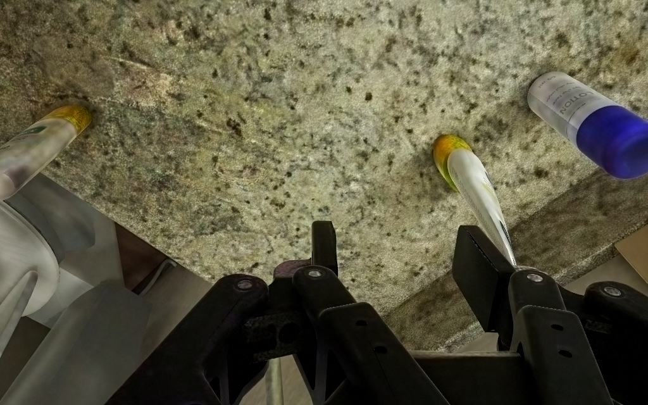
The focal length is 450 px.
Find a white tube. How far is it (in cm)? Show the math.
Location: (462, 163)
Edges: (473, 214), (498, 199)
Span in the image = sqrt((498 - 473)^2 + (214 - 199)^2) = 29 px
Physical span ≈ 2.2 cm
Distance = focal length * physical span / span in the image = 450 * 2.2 / 29 = 34.1 cm
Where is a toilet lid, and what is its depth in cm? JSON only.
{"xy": [14, 312], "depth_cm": 81.2}
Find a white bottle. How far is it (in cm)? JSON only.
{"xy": [37, 151], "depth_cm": 30.2}
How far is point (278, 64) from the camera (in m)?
0.355
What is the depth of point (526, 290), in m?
0.120
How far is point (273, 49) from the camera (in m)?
0.349
